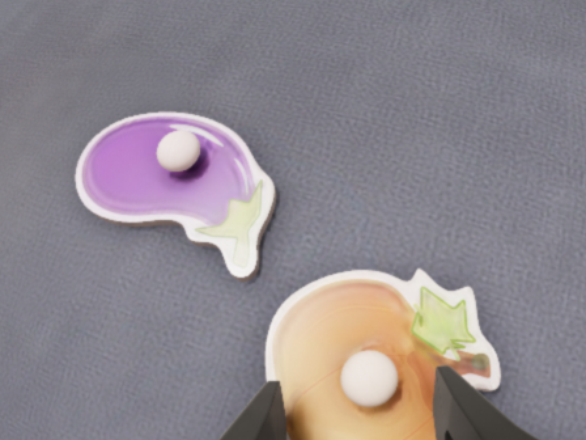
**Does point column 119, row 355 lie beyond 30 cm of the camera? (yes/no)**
No.

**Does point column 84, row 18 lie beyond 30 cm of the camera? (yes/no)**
No.

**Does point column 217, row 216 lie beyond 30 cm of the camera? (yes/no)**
No.

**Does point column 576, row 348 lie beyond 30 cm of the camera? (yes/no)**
No.

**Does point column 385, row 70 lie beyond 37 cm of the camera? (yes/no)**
No.

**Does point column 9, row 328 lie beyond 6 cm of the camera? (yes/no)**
Yes.

